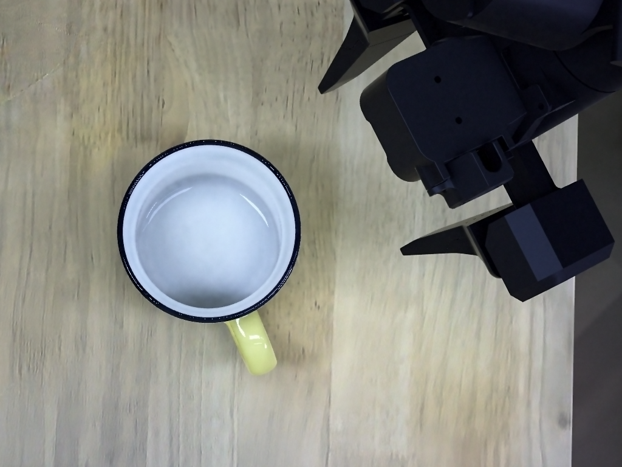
What's the depth to the yellow mug seen at (226, 234)?
about 1064 mm

Determine whether point (108, 299) is located at a distance greater than 1800 mm from the camera. Reply YES or NO.
NO

what is distance between point (477, 73) and the yellow mug seen at (226, 234)
about 273 mm

